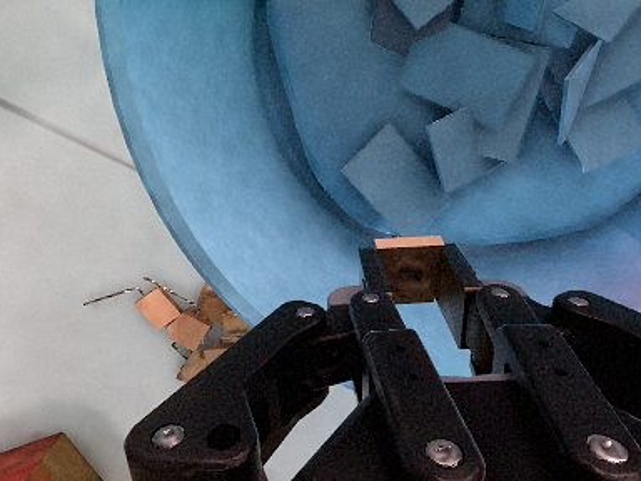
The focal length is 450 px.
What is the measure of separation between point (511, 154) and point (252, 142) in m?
0.136

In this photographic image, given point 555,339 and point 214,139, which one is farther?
point 214,139

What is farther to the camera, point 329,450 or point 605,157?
point 605,157

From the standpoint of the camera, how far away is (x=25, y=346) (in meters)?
0.344

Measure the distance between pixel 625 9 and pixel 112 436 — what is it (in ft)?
1.444

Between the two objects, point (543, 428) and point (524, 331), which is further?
point (524, 331)

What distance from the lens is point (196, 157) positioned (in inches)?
7.72

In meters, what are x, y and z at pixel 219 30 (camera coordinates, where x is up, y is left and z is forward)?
(0.101, 0.049, 0.220)

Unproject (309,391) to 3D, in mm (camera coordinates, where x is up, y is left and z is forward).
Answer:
(-41, 3, 122)

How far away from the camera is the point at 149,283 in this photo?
323 millimetres

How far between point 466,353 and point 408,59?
15.3 cm

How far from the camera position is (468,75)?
22.3 centimetres

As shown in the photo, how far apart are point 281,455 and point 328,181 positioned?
24.5 cm

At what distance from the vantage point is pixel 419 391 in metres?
0.083

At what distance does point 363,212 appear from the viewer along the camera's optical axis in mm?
268

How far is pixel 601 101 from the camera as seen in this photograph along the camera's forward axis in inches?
9.00

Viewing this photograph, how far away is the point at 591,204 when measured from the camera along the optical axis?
0.867ft
